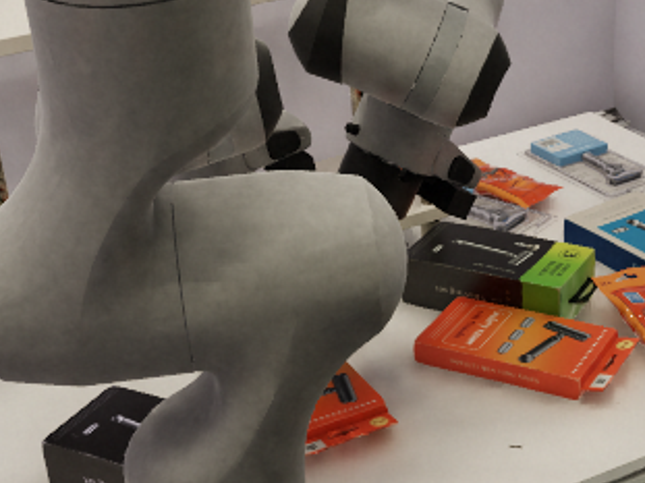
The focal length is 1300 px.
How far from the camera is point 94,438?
3.682 ft

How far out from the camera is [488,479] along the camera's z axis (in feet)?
3.647

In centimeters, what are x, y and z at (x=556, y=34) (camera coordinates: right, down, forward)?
(32.7, -28.9, 180.9)

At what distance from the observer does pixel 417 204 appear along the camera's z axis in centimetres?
146.9

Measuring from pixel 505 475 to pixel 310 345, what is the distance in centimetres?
44.6

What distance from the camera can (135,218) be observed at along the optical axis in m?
0.672

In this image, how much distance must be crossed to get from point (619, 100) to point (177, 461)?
127.7cm

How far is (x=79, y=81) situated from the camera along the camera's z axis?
63.0 centimetres

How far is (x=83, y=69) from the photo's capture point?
0.624 metres

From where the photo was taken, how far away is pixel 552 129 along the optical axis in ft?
5.928

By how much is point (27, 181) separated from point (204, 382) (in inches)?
7.03

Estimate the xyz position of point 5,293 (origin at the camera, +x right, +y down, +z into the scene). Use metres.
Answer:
(-0.168, 0.028, 0.701)

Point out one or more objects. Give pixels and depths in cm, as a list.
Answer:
- orange razor box (575, 351): 123.7 cm
- razor blister pack (575, 148): 169.1 cm

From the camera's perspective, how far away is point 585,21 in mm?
1823

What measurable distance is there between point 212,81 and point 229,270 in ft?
0.374
